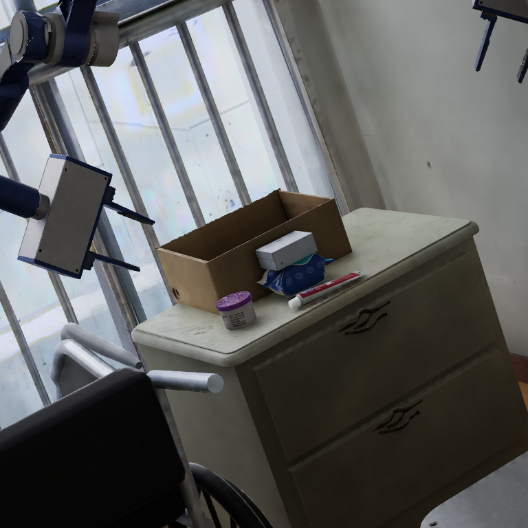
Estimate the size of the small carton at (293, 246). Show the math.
Physical span ≈ 10.4 cm
Edges: (259, 263), (313, 237)
Span in pixels = √((313 - 259)² + (263 - 237)²) = 60 px
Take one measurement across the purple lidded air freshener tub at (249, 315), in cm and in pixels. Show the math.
Physical span ≈ 5.7 cm
Edges: (223, 322), (254, 311)
Span in pixels = √((254 - 223)² + (322 - 311)²) = 33 px
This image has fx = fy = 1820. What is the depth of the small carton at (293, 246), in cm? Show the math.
Depth = focal length · physical span / span in pixels = 1820 · 10.4 / 60 = 315.5 cm
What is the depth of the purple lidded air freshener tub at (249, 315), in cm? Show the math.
Depth = focal length · physical span / span in pixels = 1820 · 5.7 / 33 = 314.4 cm
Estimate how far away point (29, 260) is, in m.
2.481
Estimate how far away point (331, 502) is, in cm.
307.5
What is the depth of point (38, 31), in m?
2.172
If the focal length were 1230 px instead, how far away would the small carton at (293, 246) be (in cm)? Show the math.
Depth = focal length · physical span / span in pixels = 1230 · 10.4 / 60 = 213.2 cm
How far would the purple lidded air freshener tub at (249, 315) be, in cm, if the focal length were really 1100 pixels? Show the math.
Depth = focal length · physical span / span in pixels = 1100 · 5.7 / 33 = 190.0 cm
